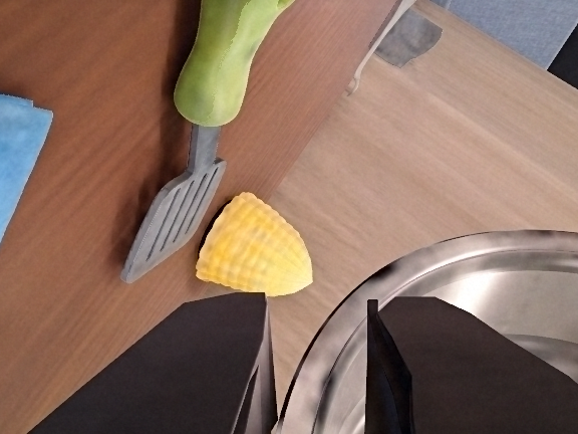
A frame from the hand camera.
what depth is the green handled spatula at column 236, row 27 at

104 millimetres.

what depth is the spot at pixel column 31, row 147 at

80 millimetres.

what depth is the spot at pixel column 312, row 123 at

246 millimetres.

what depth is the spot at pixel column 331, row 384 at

69 millimetres.

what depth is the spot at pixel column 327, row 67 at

225 millimetres.

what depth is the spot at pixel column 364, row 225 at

235 millimetres.

